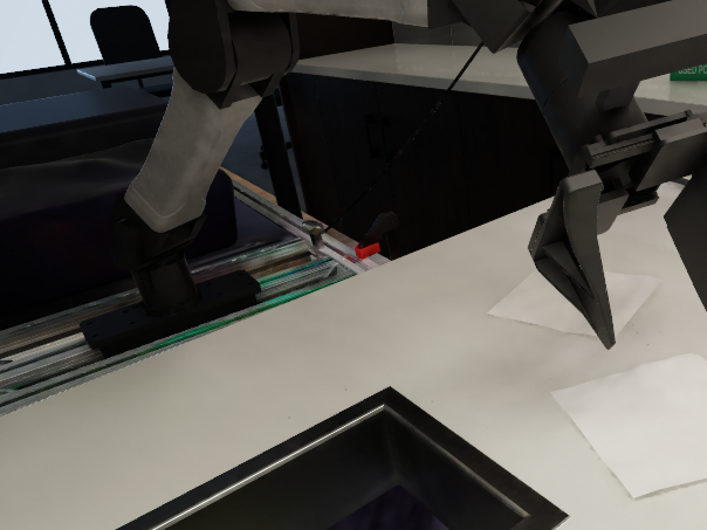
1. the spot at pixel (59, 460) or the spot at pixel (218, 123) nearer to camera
The spot at pixel (59, 460)
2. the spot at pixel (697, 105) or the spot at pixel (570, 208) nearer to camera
The spot at pixel (570, 208)
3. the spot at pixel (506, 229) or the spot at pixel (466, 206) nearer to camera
The spot at pixel (506, 229)
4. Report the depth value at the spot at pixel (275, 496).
Roughly 44 centimeters
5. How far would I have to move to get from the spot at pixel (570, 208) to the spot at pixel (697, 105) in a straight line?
Roughly 106 centimeters
